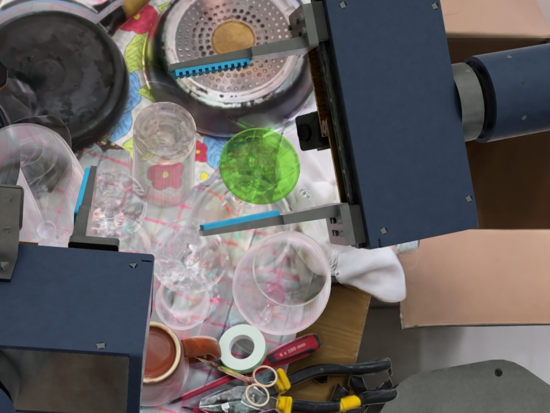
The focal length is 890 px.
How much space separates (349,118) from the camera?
541 millimetres

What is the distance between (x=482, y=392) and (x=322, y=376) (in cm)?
45.6

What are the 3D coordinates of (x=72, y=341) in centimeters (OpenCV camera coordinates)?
(-9.1, 6.0, 39.7)

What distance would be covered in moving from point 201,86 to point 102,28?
0.458 feet

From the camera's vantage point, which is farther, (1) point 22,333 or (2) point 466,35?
(2) point 466,35

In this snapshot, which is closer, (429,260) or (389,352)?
(429,260)

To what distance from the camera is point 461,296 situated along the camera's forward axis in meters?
1.25

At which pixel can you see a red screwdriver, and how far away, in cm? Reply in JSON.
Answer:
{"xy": [301, 349], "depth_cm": 93.2}

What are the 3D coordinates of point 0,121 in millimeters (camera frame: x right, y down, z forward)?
(-222, -69, 718)

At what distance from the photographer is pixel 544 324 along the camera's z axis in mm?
1239

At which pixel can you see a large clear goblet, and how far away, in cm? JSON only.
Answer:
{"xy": [281, 296], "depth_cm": 85.1}

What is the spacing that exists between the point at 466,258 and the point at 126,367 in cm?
95.9

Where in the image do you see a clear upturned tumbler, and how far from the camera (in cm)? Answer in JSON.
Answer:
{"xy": [163, 134], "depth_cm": 87.2}

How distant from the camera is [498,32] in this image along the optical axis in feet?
4.76

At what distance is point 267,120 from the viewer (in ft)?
3.31

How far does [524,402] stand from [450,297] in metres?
0.21

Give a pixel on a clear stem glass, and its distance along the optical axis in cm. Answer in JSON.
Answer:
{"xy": [186, 301], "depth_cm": 85.1}

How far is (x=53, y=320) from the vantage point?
16.02 inches

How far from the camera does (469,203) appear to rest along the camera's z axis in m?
0.56

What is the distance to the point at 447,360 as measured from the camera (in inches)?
68.37

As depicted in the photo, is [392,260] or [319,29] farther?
[392,260]
